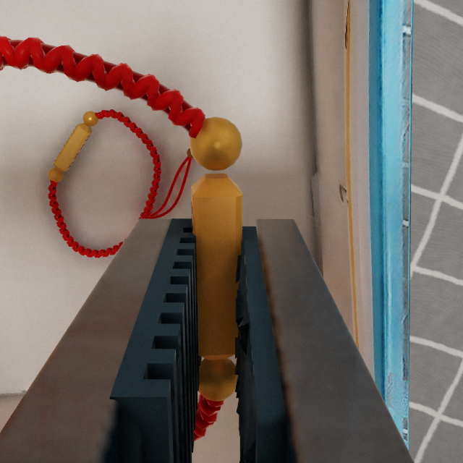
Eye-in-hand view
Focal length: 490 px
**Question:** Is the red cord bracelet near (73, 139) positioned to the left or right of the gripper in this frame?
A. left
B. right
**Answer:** A.

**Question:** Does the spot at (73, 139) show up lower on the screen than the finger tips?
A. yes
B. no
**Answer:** B.

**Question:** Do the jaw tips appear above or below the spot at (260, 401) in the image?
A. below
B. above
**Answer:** B.

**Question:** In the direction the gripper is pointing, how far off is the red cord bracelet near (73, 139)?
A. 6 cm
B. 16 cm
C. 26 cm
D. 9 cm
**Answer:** B.

